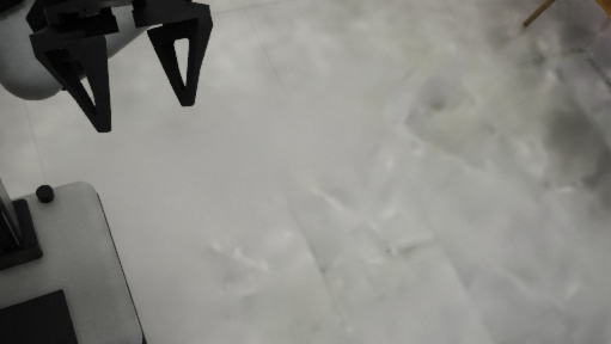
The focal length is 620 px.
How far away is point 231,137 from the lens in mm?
1953

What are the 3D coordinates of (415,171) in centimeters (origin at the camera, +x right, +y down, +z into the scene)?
(36.1, -0.2, 201.8)

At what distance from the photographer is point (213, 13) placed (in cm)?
220.7

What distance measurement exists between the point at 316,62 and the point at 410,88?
1.148 ft

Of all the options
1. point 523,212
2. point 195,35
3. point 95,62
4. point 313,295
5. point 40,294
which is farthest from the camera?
point 523,212

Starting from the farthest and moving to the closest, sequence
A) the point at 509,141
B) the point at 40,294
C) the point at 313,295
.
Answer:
the point at 509,141, the point at 313,295, the point at 40,294

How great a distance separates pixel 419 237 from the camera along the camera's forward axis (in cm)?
189.5

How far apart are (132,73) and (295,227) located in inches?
29.39

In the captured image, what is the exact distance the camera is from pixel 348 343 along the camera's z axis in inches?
66.31

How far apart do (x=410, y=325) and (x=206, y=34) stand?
4.543ft

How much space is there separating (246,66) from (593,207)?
1.270 m

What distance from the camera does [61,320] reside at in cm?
139.1

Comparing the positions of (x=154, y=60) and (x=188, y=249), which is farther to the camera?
(x=154, y=60)

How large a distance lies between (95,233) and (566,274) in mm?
1404

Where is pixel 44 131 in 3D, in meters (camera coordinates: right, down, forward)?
(-0.780, -0.120, 1.843)

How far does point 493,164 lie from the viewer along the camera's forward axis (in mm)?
2092

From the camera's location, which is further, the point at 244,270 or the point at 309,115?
the point at 309,115

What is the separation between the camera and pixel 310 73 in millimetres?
2148

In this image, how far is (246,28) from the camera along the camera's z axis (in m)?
2.201

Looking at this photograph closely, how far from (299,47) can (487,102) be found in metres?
0.708

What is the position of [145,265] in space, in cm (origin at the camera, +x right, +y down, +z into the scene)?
(-44.0, 25.8, 169.1)

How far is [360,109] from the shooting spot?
210.8 centimetres

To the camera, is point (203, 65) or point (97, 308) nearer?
point (97, 308)
